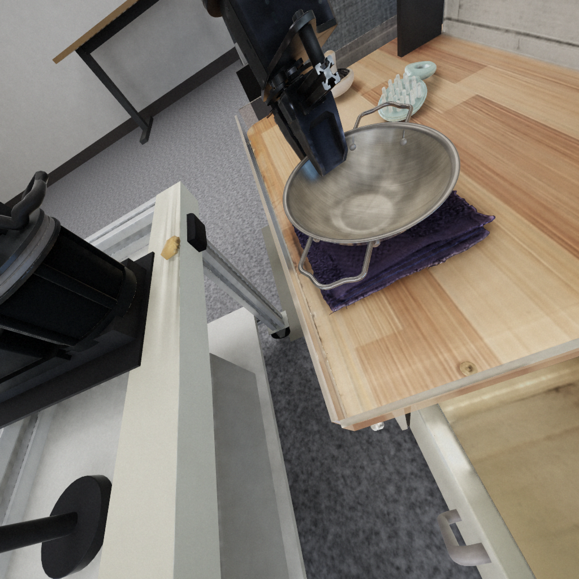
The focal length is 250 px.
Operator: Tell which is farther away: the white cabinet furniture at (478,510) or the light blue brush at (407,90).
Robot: the light blue brush
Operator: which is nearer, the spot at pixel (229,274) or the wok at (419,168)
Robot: the wok at (419,168)
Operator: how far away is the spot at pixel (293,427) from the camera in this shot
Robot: ~0.640m
